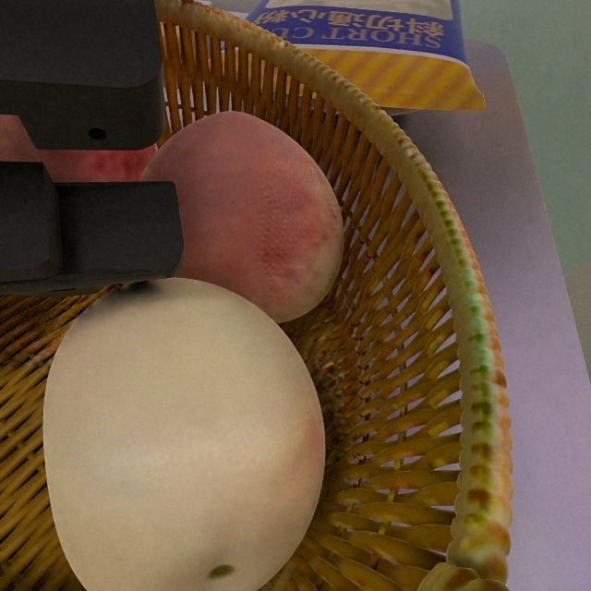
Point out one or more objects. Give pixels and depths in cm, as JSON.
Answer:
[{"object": "woven wicker basket", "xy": [349, 560], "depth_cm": 8.4}, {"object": "cream round fruit", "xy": [207, 407], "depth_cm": 6.8}]

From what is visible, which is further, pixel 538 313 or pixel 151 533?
pixel 538 313

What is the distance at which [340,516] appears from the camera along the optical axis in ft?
0.35

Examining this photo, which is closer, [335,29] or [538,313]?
[538,313]

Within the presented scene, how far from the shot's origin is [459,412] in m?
0.07

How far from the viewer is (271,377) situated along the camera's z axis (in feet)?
0.25

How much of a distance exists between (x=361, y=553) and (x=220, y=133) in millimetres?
116

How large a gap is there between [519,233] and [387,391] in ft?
0.49

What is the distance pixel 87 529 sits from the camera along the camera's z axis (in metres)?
0.07

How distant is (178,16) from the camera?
14.1cm

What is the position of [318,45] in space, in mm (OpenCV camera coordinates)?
(12, -136, 200)

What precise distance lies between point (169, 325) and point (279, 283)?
0.04 m

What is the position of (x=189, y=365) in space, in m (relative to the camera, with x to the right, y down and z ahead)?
(-0.020, 0.013, 0.071)

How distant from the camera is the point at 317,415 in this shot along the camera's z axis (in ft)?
0.28

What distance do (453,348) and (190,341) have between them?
0.05 metres

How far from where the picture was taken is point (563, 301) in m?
0.18

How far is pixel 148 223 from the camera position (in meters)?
0.07

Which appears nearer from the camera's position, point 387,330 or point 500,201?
point 387,330
